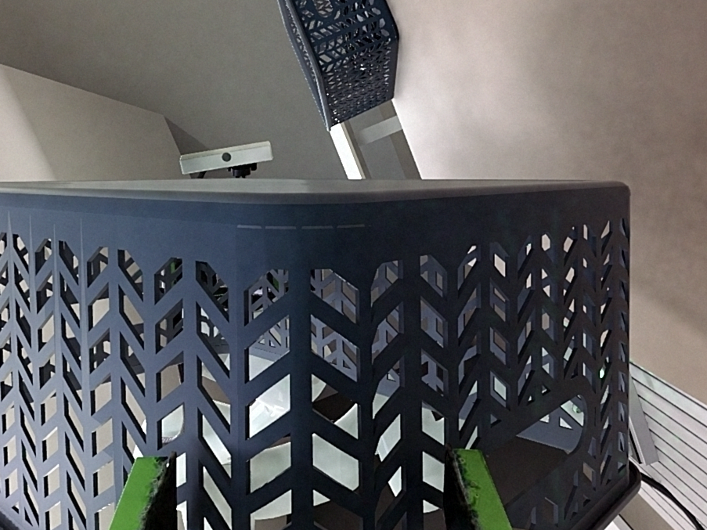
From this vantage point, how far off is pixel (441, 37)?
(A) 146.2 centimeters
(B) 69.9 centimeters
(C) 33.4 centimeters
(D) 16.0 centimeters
(B)
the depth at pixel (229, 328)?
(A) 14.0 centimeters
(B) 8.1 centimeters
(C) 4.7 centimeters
(A)
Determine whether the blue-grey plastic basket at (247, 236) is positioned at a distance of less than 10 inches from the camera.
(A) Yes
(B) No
(A)
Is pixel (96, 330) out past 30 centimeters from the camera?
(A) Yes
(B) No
(B)
